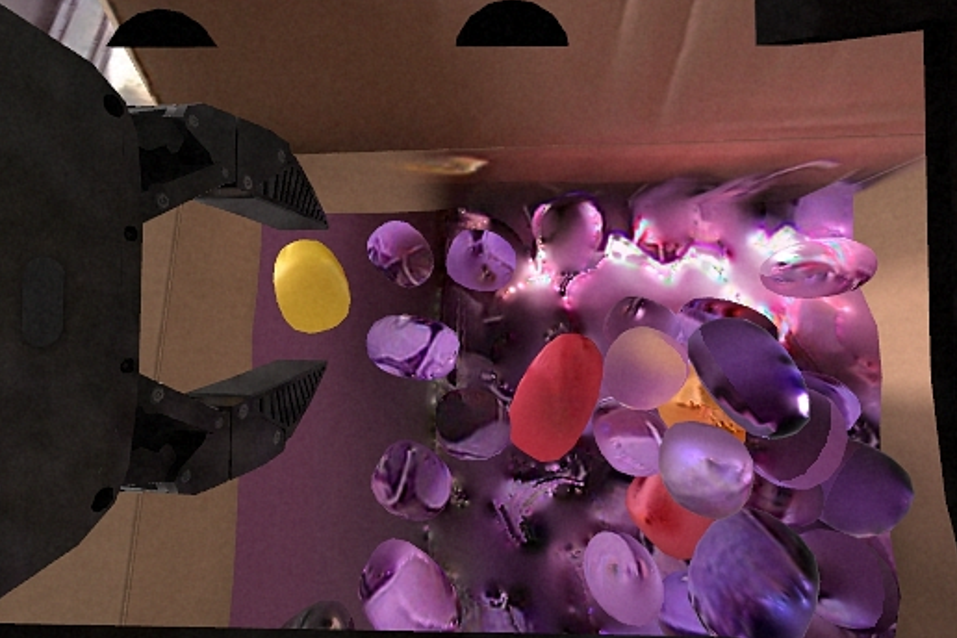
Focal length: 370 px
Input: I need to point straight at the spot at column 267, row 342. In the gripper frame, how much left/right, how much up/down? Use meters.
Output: 0.035 meters to the left / 0.029 meters down
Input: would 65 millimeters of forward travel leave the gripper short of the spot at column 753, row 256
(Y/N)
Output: N
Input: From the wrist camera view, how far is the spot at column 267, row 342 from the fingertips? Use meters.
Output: 0.049 meters
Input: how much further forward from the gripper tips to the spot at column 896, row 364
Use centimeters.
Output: 1.6 centimeters
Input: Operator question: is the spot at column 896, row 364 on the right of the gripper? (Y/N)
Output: Y
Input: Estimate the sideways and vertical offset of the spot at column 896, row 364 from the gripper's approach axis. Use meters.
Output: 0.315 meters to the right / 0.037 meters down
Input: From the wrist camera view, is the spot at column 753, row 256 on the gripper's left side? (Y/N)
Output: N
